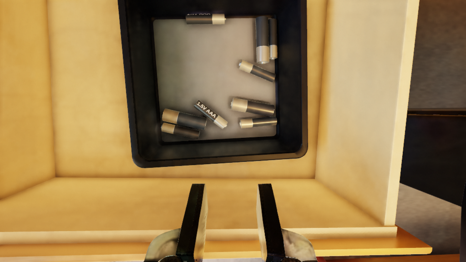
By how much, and which way, is the small battery at (253,71) off to the side of the gripper? In inches, please. Round it. Reply in plain English.
Relative to the jaws, the side-to-side position of the small battery at (253,71) is 1 inch right.
Gripper-frame vertical error to the small battery at (253,71)? In inches, please. Round it. Reply in plain English.
In the gripper's frame, the small battery at (253,71)'s up/down displacement from the approach line is 1 inch up.
Are my finger tips less than 1 inch off from point (238,244)? Return a boolean.
false
side-to-side offset of point (150,155) from fingertips
In inches, please. Round it. Reply in plain English.
The off-center distance of point (150,155) from the gripper centerline is 3 inches left.
How deep is the small battery at (253,71) relative to the fingertips, in the gripper's pointing direction? In inches, please. Round it. Reply in plain English.
Ignoring sideways offset, the small battery at (253,71) is ahead of the fingertips along the tool axis by 6 inches.
Quick one: fingertip distance to the large battery at (240,107)? In inches, please. Round it. Reply in plain English.
The separation between the fingertips and the large battery at (240,107) measures 6 inches.
Distance, please: fingertips to point (292,29). In inches, please. Round it. Reply in plain English.
The gap from the gripper tips to point (292,29) is around 7 inches.
